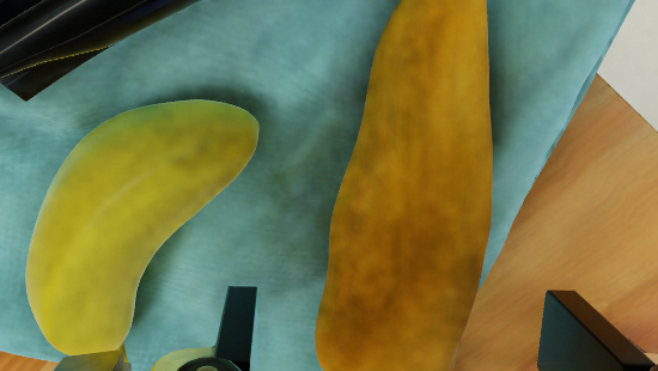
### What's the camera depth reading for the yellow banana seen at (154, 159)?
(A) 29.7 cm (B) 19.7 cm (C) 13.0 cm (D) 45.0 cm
C

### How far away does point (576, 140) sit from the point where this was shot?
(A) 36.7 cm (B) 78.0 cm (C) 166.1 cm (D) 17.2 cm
D

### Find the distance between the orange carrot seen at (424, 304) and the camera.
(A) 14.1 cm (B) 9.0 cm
A

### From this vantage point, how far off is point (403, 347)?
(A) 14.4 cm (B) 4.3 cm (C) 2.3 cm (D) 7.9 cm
A

